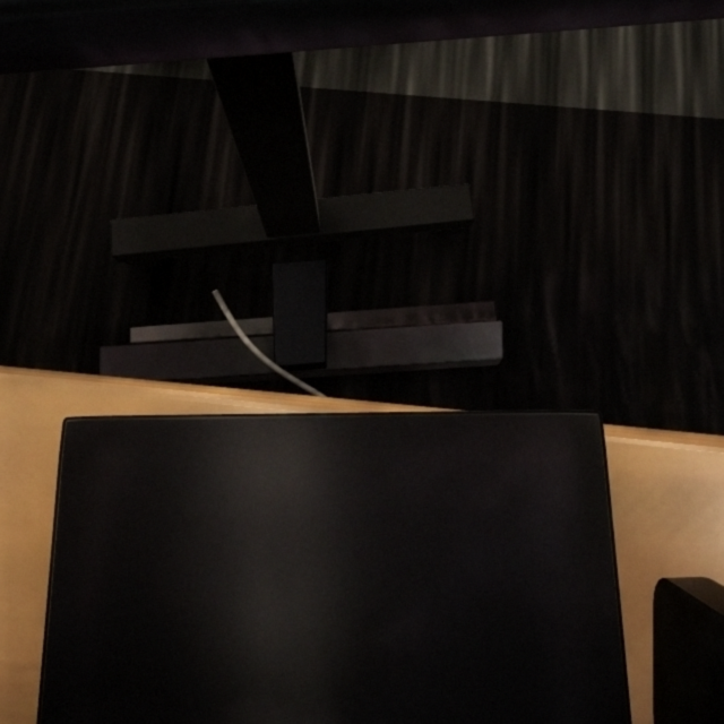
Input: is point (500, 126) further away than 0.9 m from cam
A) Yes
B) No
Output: A) Yes
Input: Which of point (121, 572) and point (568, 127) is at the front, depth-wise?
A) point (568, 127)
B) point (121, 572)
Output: B) point (121, 572)
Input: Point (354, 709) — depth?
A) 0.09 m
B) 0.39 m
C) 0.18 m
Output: A) 0.09 m
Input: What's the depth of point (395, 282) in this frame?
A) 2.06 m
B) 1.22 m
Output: B) 1.22 m
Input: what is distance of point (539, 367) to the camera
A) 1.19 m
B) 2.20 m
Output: A) 1.19 m
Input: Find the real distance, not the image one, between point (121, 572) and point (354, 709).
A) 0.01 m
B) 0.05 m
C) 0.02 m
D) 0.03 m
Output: D) 0.03 m
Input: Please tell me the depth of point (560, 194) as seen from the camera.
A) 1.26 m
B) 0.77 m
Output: A) 1.26 m
